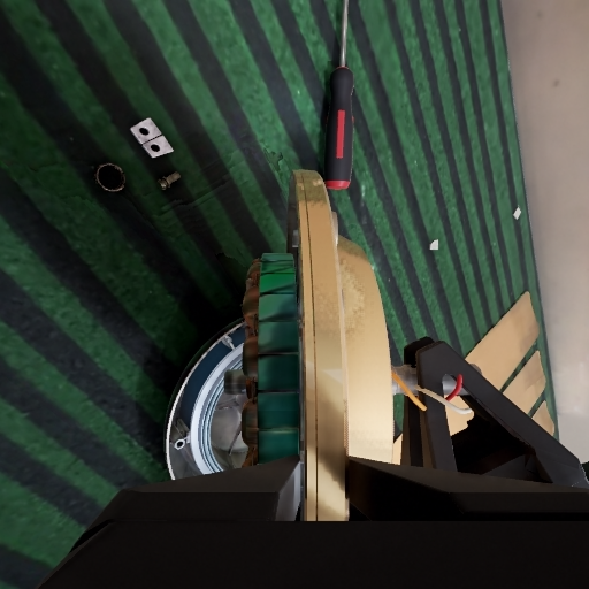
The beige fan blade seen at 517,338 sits 70.4 centimetres from the camera.
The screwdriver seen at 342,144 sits 35.3 centimetres from the camera.
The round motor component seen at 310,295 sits 9.9 centimetres from the camera.
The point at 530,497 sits 4.0 centimetres from the camera.
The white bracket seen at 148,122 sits 27.4 centimetres from the camera.
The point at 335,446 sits 9.0 centimetres from the camera.
